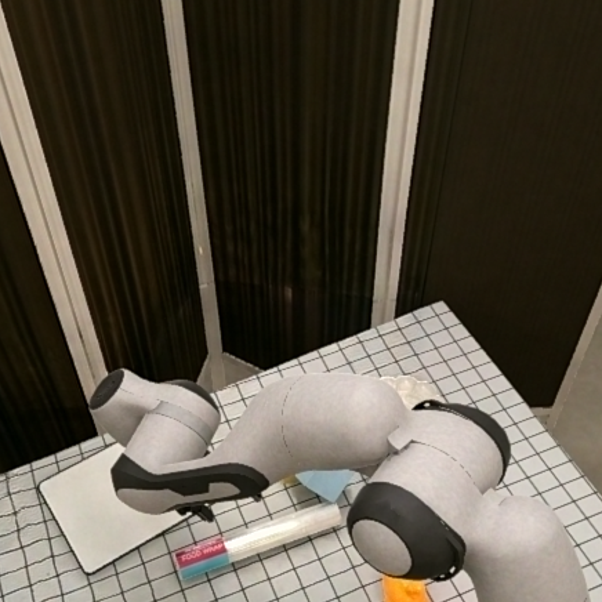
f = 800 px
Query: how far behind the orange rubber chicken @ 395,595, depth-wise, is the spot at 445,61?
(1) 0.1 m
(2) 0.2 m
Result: (2)
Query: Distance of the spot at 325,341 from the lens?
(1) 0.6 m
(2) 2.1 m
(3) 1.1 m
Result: (2)
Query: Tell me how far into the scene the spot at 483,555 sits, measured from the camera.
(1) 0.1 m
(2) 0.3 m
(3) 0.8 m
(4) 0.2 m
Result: (3)
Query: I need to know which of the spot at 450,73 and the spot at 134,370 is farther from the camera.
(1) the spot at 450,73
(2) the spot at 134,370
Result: (2)
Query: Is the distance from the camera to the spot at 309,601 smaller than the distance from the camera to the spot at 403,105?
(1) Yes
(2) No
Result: (1)
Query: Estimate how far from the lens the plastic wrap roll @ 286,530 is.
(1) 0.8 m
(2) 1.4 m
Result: (2)
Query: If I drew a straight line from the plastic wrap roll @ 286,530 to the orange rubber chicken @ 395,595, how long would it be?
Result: 0.2 m.
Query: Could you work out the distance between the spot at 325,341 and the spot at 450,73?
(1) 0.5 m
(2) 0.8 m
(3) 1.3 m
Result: (2)
